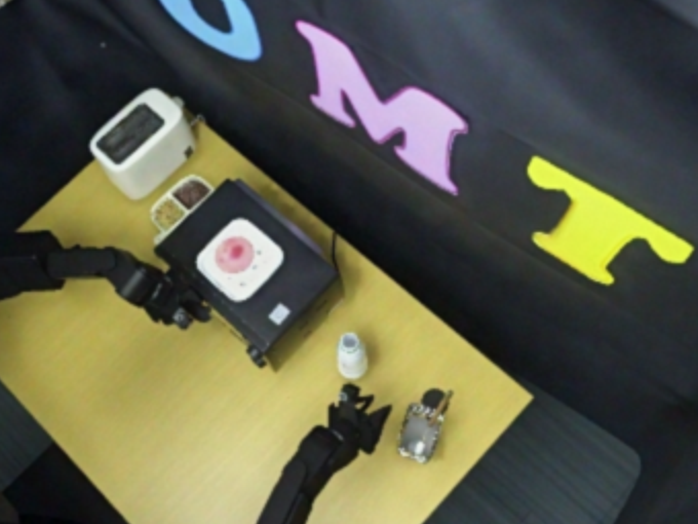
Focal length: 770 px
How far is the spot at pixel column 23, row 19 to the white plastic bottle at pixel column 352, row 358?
~1.26 m
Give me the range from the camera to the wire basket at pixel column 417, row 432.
~1.65 m
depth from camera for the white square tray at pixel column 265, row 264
~1.60 m
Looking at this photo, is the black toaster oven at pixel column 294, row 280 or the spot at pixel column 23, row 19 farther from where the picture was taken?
the spot at pixel column 23, row 19
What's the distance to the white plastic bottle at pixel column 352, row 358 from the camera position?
~1.57 m
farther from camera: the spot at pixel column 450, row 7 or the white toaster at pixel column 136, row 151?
the white toaster at pixel column 136, row 151
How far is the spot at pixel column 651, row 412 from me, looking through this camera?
~2.00 m
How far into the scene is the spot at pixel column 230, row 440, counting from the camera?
~1.66 m
